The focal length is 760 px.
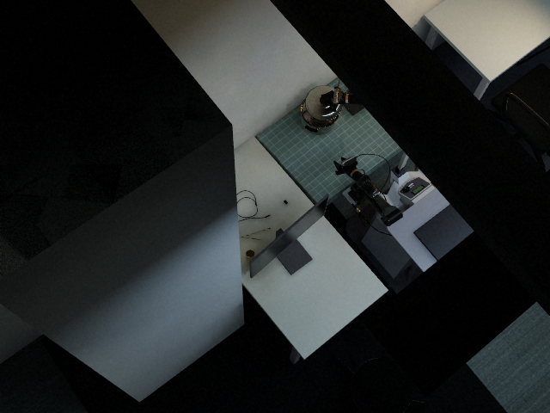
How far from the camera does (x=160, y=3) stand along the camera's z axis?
2.766 meters

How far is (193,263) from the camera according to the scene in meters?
2.987

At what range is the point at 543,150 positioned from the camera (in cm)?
479.1

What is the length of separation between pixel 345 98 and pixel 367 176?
463mm

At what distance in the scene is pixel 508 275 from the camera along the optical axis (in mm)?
2614

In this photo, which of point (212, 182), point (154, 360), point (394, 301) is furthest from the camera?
point (154, 360)

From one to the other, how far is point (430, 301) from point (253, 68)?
5.418 ft

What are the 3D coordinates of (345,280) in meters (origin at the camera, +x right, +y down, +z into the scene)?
(0.385, 0.404, 4.150)

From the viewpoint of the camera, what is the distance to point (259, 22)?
3387 millimetres

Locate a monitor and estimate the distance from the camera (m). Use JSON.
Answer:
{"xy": [295, 258], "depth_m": 4.174}

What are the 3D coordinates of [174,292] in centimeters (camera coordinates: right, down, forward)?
(-41.8, 36.0, 315.1)

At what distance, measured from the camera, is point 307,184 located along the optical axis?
433.7 centimetres

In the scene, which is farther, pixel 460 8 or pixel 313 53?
pixel 460 8

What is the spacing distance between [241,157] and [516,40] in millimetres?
1887

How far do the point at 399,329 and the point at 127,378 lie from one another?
183.1 cm

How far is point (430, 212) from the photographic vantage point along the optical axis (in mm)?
4233

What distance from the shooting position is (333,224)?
5.046 m

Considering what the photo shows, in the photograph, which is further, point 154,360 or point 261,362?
point 261,362
